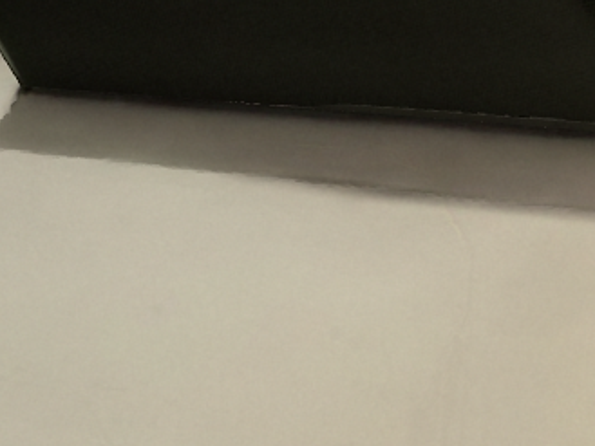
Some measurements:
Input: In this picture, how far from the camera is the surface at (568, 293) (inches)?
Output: 15.7
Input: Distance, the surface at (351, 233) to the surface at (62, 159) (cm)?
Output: 13.4
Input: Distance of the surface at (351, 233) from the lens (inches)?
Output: 17.4
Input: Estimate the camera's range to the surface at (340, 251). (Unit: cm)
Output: 43.7
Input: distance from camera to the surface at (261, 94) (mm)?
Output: 498
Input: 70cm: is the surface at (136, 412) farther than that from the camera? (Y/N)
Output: N
